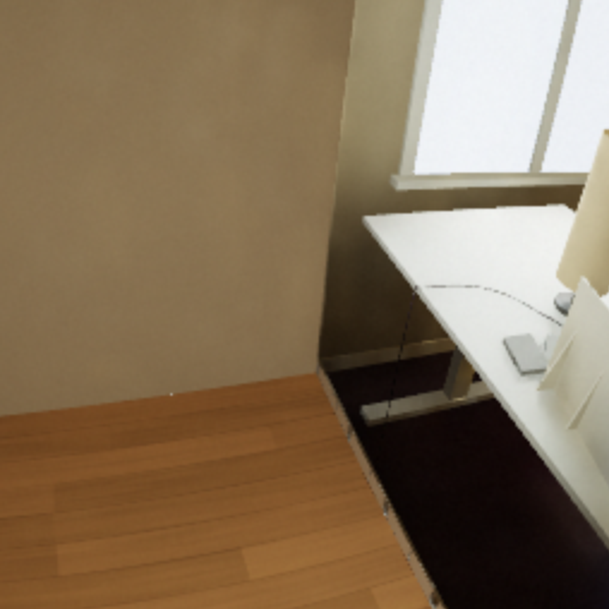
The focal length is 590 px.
### Depth reading at the desk lamp @ column 591, row 250?
approx. 4.1 feet

### The point at column 427, row 451 and the point at column 202, row 567: which of them is farther from the lens?
the point at column 427, row 451

### Next, the distance between the point at column 516, row 240 and the desk lamp @ column 591, row 250.
approx. 1.5 feet

